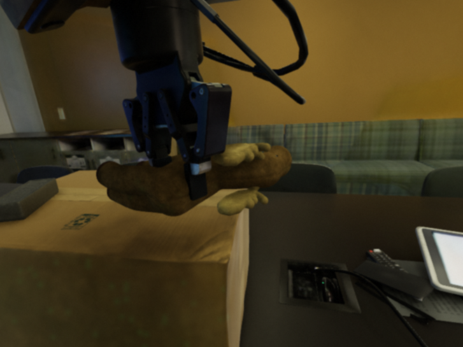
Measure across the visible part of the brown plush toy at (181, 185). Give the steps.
True size ≈ 21.4 cm
Endpoints: (108, 196), (288, 171)
Apparent size = √((288 - 108)² + (196 - 171)²) = 182 px
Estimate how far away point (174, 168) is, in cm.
24.0
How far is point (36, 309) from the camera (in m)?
0.34
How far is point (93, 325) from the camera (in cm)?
33.3
